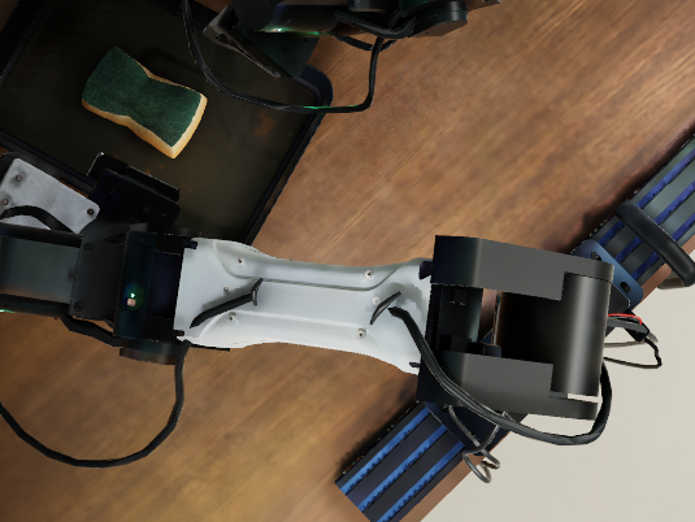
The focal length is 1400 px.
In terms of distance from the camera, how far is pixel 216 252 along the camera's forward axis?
0.838 metres

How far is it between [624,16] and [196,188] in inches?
15.84

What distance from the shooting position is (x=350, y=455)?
3.894 feet

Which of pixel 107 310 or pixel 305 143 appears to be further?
pixel 305 143

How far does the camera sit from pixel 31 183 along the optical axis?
999 mm

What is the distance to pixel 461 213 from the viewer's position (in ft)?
3.940

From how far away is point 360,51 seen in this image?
47.48 inches

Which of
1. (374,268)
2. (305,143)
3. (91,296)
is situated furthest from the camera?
(305,143)

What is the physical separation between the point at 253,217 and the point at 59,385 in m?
0.215

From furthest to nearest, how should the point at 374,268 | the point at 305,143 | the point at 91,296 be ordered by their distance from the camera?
1. the point at 305,143
2. the point at 91,296
3. the point at 374,268

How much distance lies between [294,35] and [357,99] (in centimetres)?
15.5

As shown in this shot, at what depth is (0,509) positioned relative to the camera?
3.858 ft

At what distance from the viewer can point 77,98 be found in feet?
3.896

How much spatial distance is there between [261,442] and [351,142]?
0.267 metres

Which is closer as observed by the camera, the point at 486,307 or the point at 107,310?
the point at 107,310

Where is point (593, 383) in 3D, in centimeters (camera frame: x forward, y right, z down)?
(78.0, 13.8, 6.9)

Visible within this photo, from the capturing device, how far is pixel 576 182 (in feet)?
3.955

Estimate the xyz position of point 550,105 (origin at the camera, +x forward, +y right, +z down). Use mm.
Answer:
(1209, 177, -135)

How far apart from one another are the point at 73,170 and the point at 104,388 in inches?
7.30

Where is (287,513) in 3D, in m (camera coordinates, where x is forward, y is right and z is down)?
(1.183, -0.050, 0.213)

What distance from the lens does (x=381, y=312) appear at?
757 mm

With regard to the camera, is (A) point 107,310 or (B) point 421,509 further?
(B) point 421,509

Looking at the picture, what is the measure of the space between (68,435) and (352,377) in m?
0.243
